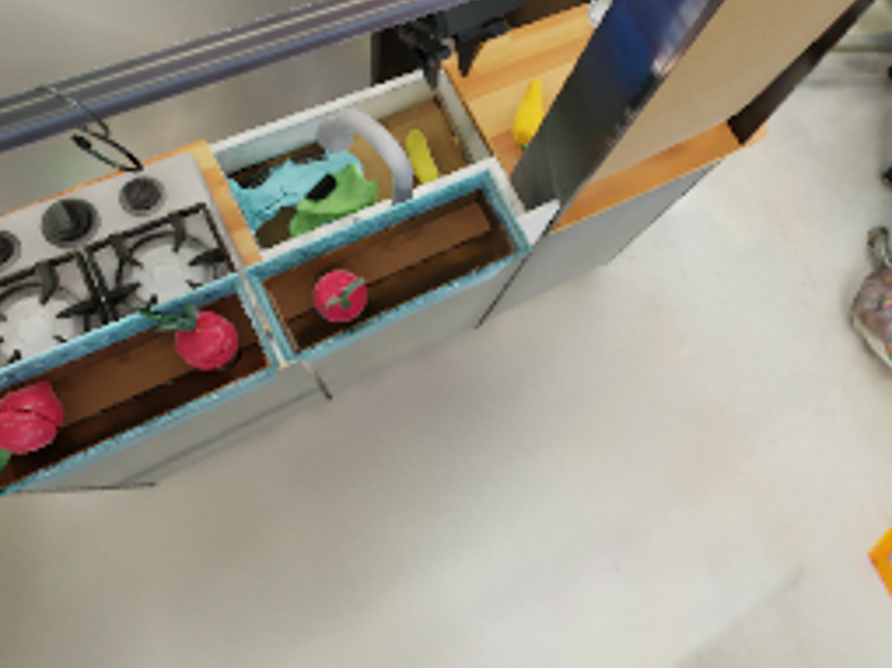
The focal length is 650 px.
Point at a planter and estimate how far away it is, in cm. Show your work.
Position in the image: (421, 257)
Edges: (266, 320), (513, 210)
Apparent size = sqrt((513 - 266)^2 + (320 - 210)^2) = 270 px
Physical size ≈ 26.5 cm
Distance = focal length * physical size / apparent size = 650 * 26.5 / 270 = 63.8 cm
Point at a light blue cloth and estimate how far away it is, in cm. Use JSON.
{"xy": [264, 194], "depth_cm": 81.9}
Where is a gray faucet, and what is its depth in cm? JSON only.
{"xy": [334, 138], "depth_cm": 65.8}
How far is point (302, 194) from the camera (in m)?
0.82
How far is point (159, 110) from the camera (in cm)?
138.7
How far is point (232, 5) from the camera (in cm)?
148.1
